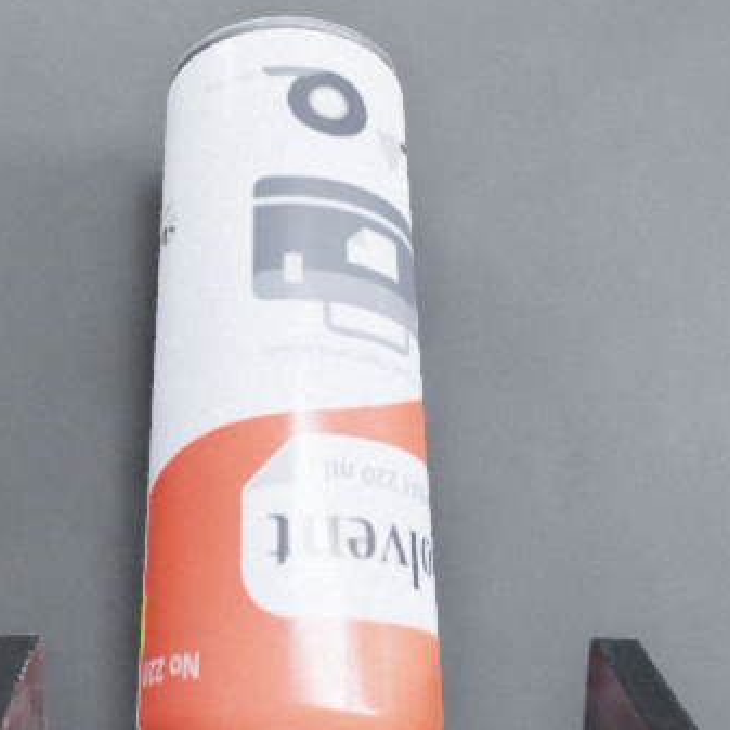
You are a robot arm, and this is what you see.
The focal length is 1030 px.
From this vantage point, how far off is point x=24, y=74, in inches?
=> about 10.2 in
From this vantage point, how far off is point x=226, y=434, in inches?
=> about 6.8 in
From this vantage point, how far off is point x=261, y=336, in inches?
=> about 7.0 in
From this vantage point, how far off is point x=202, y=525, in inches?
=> about 6.6 in
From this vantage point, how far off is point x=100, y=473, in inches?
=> about 8.6 in
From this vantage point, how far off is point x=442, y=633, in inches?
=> about 8.4 in
